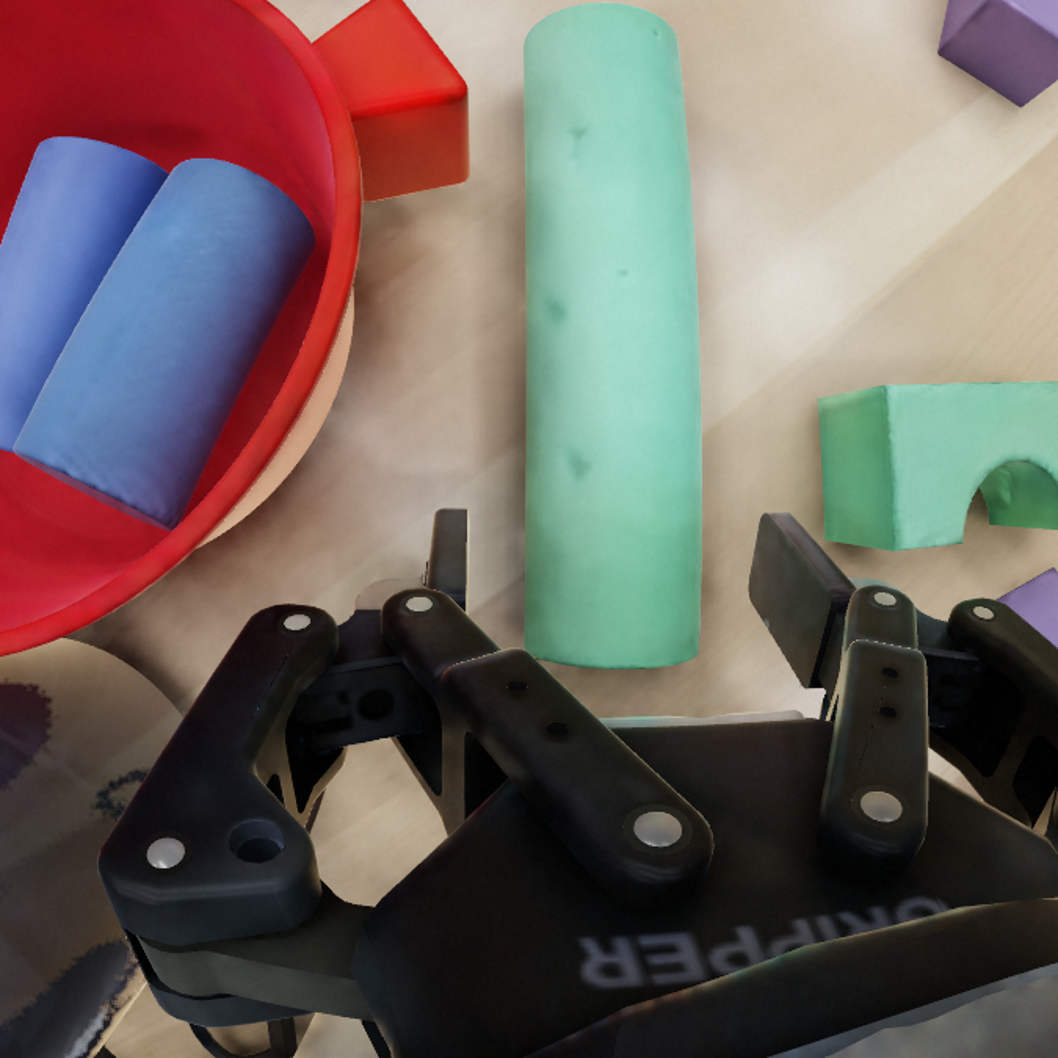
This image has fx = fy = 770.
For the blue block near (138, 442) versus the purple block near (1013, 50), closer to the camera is the blue block.
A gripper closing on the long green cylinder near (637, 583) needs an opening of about 3.8 centimeters.
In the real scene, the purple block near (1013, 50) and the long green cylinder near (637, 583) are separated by 20.3 centimeters, point to point.
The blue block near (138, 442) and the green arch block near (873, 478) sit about 15.8 centimeters from each other.
